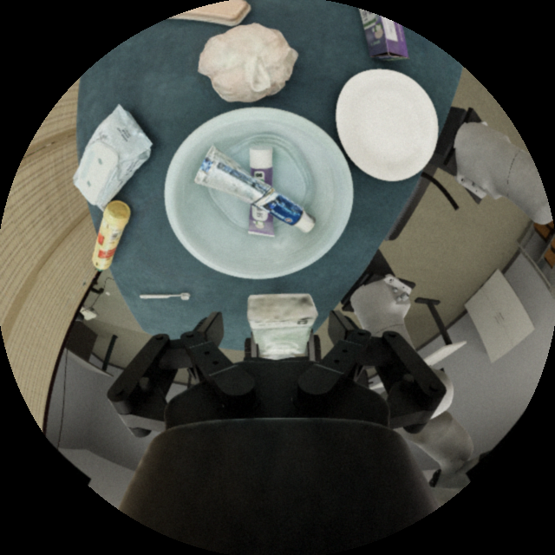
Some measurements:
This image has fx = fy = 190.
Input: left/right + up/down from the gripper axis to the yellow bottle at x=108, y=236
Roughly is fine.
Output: 34 cm left; 9 cm up
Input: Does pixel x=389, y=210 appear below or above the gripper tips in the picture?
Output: above
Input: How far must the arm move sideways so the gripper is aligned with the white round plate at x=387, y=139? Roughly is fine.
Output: 19 cm right
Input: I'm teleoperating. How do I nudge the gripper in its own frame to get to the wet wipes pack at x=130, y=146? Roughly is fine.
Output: 22 cm left; 22 cm up; 8 cm forward
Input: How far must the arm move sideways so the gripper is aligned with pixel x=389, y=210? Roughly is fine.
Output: 24 cm right
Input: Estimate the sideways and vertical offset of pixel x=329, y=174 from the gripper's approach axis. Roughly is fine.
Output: 8 cm right; 16 cm up
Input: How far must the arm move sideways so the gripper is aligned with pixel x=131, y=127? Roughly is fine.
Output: 23 cm left
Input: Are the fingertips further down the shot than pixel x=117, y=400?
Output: no
